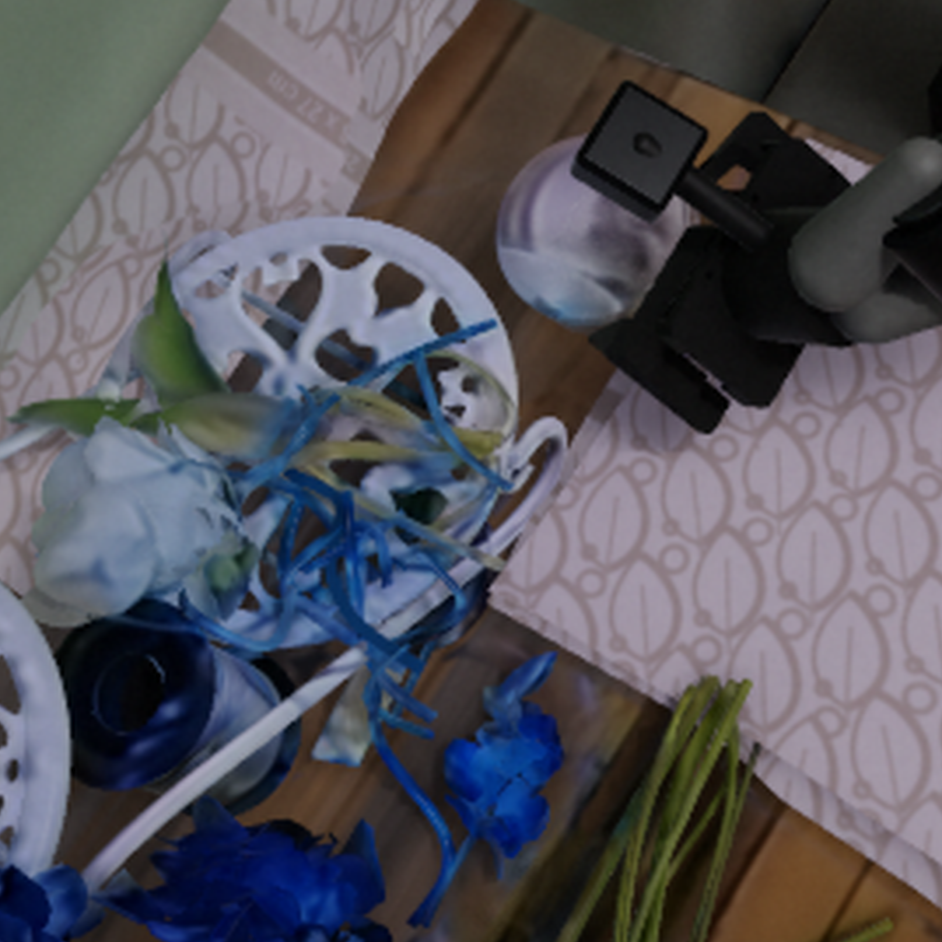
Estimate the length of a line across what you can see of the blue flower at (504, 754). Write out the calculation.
Actual size ≈ 8.6 cm
Edge pixels: (504, 682), (504, 878)
Apparent size = 878 - 682 = 196 px
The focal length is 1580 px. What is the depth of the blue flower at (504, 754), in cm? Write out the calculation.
Depth = focal length · actual size / apparent size = 1580 · 8.6 / 196 = 69.3 cm
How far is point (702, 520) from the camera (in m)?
0.745
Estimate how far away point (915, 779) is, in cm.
67.7
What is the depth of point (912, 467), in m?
0.727
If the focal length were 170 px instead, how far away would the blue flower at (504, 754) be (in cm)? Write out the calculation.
Depth = focal length · actual size / apparent size = 170 · 8.6 / 196 = 7.5 cm
